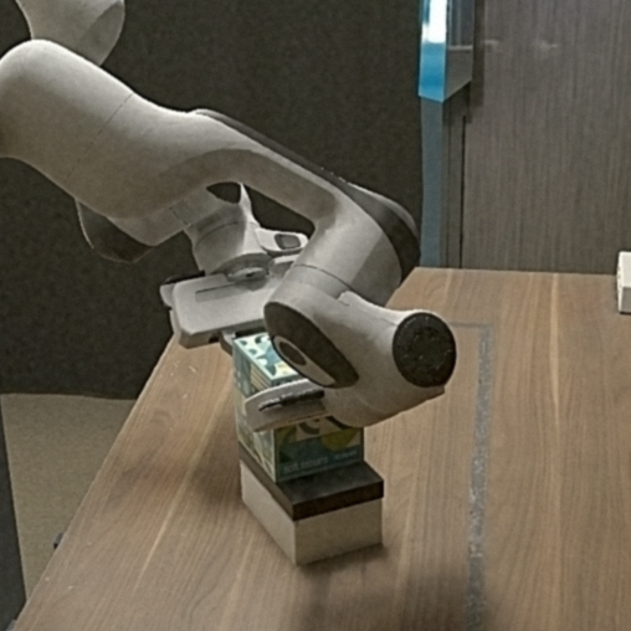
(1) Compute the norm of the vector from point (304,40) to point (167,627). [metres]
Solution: 2.13
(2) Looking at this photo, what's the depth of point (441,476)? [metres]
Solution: 1.76
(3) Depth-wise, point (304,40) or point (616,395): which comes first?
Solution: point (616,395)
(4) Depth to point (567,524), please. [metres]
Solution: 1.66
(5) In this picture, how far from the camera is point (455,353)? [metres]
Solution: 1.33
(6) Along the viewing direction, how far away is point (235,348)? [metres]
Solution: 1.63
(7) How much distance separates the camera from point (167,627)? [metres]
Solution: 1.50
